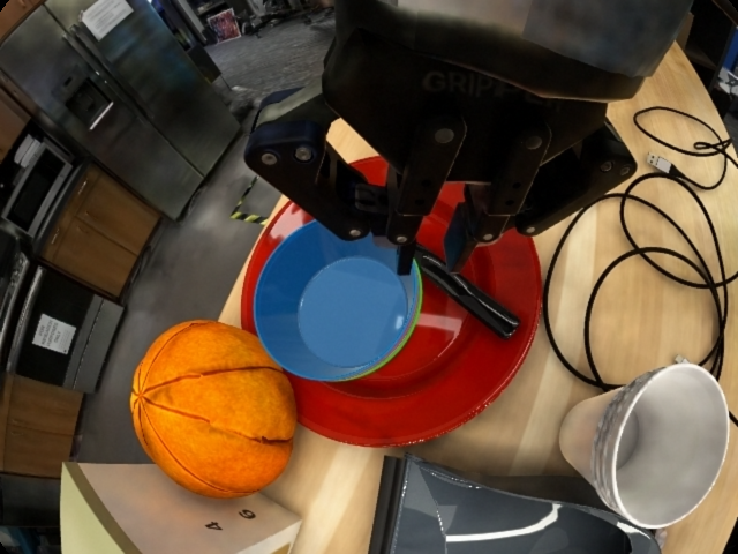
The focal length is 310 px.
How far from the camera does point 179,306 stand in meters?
1.674

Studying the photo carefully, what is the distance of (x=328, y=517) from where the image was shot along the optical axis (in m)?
0.202

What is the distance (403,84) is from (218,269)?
1839 mm

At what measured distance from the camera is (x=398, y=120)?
0.073m

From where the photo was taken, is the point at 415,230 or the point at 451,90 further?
the point at 415,230

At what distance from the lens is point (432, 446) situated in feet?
0.678

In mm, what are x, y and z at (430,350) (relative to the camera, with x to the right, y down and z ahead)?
(47, 56, 233)

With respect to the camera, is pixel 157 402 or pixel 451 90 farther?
pixel 157 402

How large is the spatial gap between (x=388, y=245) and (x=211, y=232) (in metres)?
2.008

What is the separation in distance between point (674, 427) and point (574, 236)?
0.589 ft

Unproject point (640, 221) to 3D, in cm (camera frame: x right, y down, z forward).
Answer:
(26.1, -5.4, 21.8)

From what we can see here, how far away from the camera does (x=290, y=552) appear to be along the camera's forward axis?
0.631 ft

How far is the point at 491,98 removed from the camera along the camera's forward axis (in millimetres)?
65

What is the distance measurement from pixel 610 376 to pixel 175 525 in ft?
1.056

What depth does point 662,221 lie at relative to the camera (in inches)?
8.24

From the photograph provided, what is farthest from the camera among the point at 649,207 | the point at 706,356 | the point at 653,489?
the point at 649,207

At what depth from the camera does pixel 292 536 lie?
191mm

